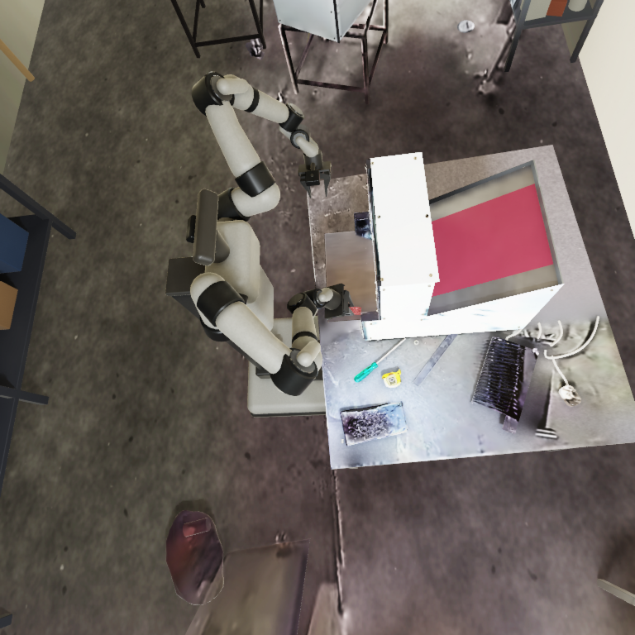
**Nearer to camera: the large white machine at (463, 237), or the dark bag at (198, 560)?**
I'd say the large white machine.

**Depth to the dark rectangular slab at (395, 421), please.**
Depth: 4.7ft.

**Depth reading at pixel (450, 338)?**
5.0ft, roughly.

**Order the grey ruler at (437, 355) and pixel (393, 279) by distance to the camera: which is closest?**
The nearer one is pixel (393, 279).

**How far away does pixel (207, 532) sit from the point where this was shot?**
The camera is 6.7ft from pixel (207, 532).

